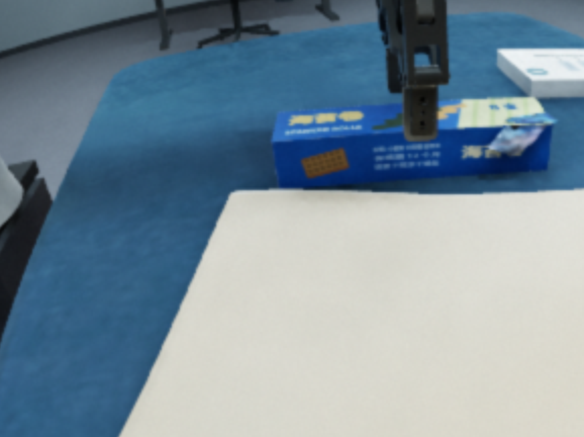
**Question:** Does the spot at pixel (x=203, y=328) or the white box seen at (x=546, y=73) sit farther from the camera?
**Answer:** the white box seen at (x=546, y=73)

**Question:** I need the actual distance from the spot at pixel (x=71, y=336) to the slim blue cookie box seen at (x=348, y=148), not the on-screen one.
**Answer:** 0.223 m

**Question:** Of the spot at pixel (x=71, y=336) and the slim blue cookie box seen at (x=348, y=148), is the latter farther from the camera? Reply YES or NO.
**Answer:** YES

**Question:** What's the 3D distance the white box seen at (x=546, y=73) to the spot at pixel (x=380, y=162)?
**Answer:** 0.258 m

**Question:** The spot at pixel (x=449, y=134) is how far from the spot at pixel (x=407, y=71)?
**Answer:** 0.091 m

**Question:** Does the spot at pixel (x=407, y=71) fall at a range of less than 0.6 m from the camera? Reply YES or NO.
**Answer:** YES

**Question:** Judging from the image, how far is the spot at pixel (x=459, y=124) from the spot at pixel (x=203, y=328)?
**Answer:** 0.227 m

